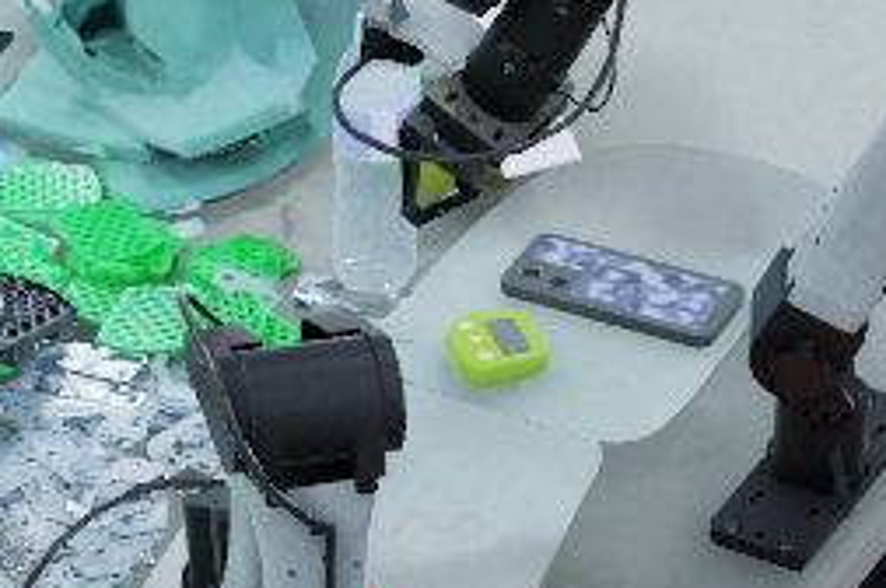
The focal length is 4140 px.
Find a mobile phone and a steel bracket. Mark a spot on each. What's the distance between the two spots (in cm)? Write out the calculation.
Mobile phone: pixel (625, 288), depth ≈ 291.7 cm
Steel bracket: pixel (127, 421), depth ≈ 275.6 cm
Offset in the image plane ≈ 33.9 cm
Depth offset = 291.7 - 275.6 = 16.1 cm
Distance = √(offset in the image plane² + depth offset²) = √(33.9² + 16.1²) = 37.5 cm
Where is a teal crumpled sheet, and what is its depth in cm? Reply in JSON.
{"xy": [218, 113], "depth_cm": 306.3}
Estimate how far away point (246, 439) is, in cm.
209.6
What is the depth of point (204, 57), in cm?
311.0
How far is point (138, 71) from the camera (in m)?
3.087
